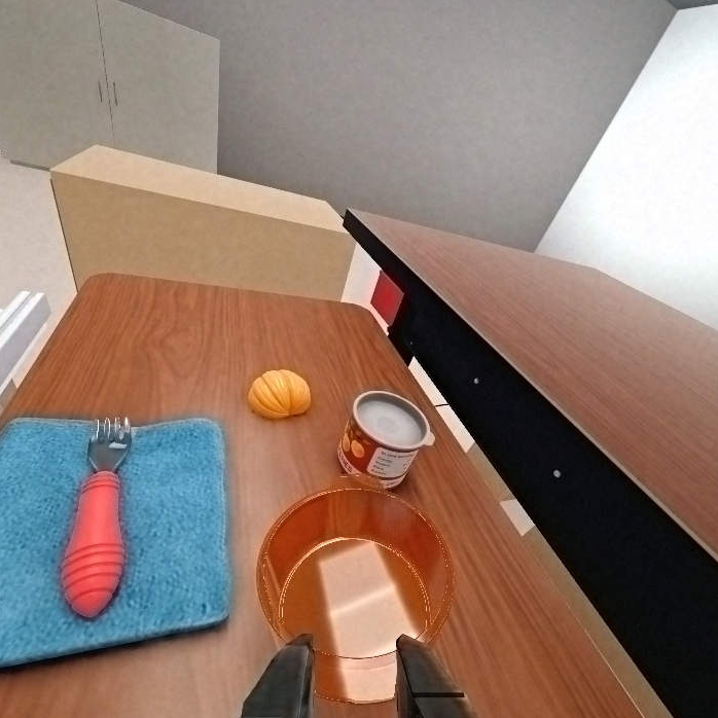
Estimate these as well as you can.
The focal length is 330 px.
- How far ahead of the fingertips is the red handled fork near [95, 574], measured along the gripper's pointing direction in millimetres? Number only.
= 46
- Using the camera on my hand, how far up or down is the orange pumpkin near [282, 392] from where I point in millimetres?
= 120 up
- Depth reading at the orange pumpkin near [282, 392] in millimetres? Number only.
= 304
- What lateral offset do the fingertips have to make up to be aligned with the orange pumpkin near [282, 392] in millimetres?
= 60 left
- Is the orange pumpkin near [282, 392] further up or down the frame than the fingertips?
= up
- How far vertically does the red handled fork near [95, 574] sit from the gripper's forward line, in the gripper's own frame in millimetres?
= 15 up
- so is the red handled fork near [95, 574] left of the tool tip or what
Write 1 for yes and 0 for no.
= 1
